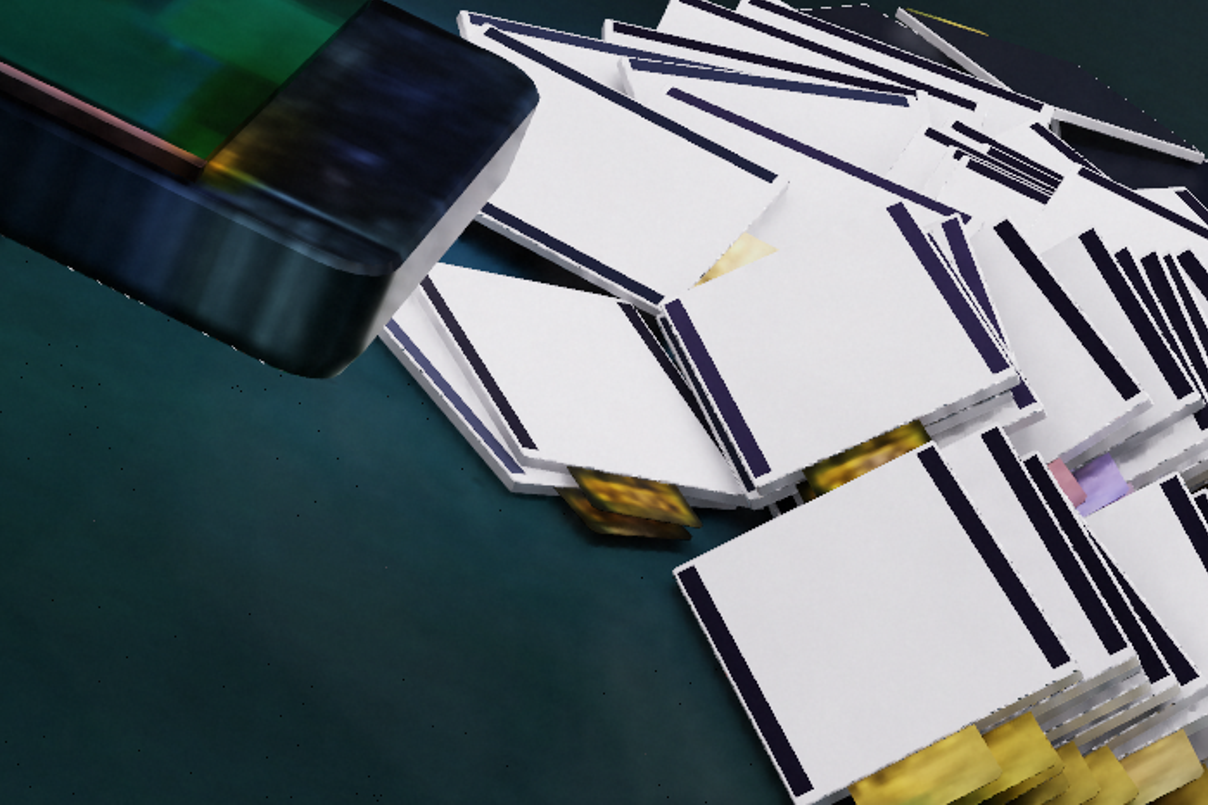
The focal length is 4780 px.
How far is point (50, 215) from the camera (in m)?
0.368
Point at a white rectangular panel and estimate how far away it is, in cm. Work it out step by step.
Position in the image: (814, 323)
Opposite edges: (715, 411), (961, 288)
Span in the image = sqrt((961 - 715)**2 + (411 - 288)**2) = 275 px
Physical span ~ 4.5 cm
Distance from the camera = focal length * physical span / span in the image = 4780 * 4.5 / 275 = 78.2 cm
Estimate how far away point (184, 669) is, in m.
0.656
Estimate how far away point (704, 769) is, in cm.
68.5
